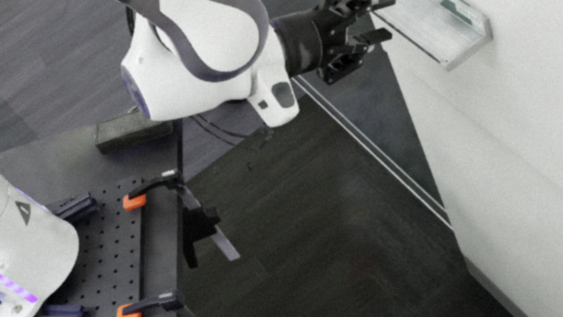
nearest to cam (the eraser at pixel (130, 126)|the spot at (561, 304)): The eraser at pixel (130, 126).
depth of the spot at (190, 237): 125.4 centimeters.
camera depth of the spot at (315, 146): 247.3 centimeters.
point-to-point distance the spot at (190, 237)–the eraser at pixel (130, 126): 20.0 centimeters.
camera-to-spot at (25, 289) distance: 106.1 centimeters.
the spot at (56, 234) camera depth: 109.5 centimeters.
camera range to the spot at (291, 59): 94.8 centimeters.
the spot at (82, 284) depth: 112.7 centimeters.
